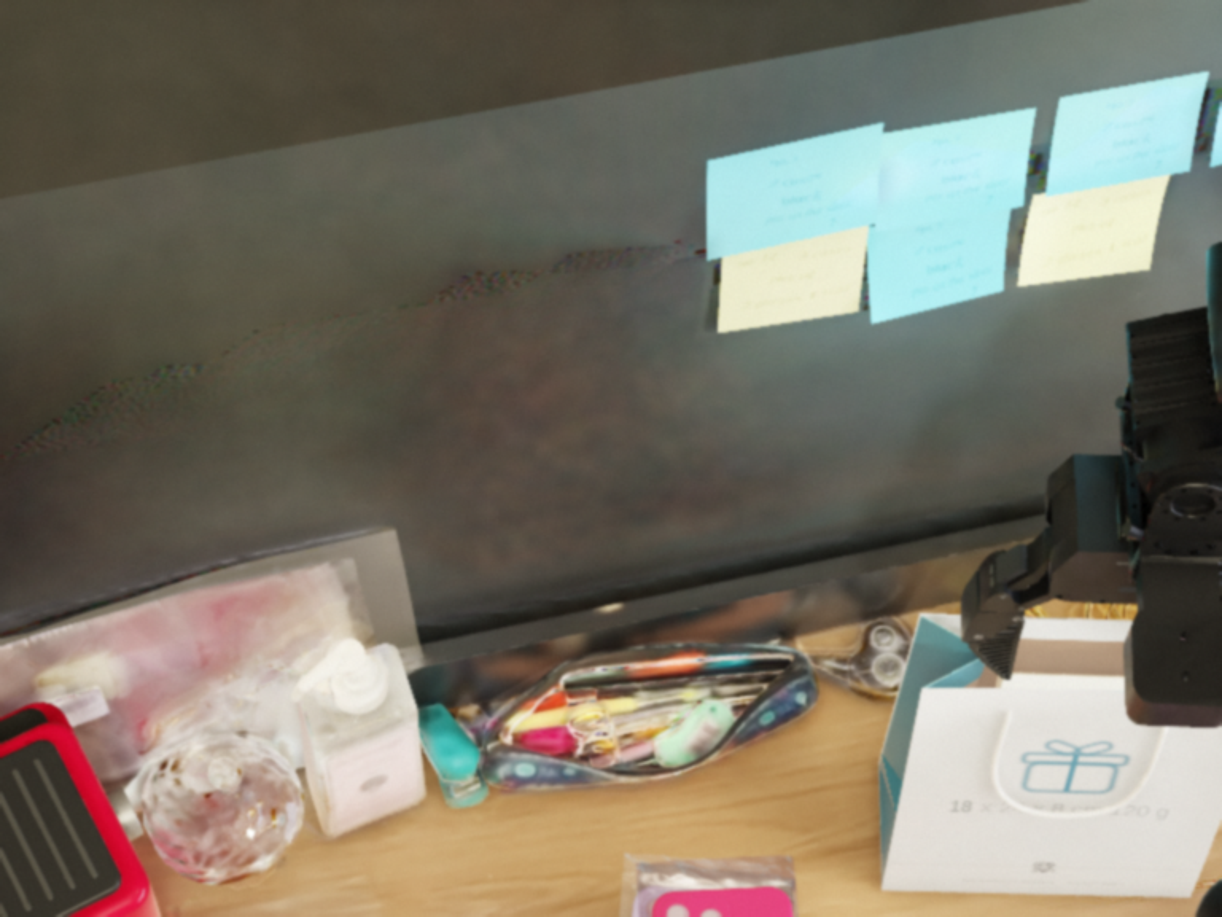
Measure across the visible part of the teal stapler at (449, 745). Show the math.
Real span ≈ 6.5 cm
Edges: (432, 705), (475, 805)
Span in pixels = √((475 − 432)² + (805 − 705)²) = 109 px
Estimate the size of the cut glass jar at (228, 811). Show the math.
Real span ≈ 9.2 cm
Edges: (143, 811), (303, 811)
Span in pixels = 303 − 143 = 160 px
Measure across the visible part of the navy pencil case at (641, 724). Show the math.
Real span ≈ 8.2 cm
Edges: (630, 646), (649, 779)
Span in pixels = √((649 − 630)² + (779 − 646)²) = 134 px
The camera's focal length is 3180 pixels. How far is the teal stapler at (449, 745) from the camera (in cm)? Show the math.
Distance = focal length × real span ÷ span in pixels = 3180 × 6.5 ÷ 109 = 189.6 cm
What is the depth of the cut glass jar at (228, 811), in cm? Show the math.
Distance = focal length × real span ÷ span in pixels = 3180 × 9.2 ÷ 160 = 182.8 cm
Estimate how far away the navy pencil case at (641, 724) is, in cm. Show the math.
Distance = focal length × real span ÷ span in pixels = 3180 × 8.2 ÷ 134 = 194.6 cm
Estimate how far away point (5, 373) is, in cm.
157.2
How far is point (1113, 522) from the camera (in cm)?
153.6
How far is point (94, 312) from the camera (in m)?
1.54
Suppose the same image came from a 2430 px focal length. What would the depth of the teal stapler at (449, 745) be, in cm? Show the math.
Distance = focal length × real span ÷ span in pixels = 2430 × 6.5 ÷ 109 = 144.9 cm
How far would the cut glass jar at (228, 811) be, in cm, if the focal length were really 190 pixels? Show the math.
Distance = focal length × real span ÷ span in pixels = 190 × 9.2 ÷ 160 = 10.9 cm
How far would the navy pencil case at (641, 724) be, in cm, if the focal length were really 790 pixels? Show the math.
Distance = focal length × real span ÷ span in pixels = 790 × 8.2 ÷ 134 = 48.3 cm
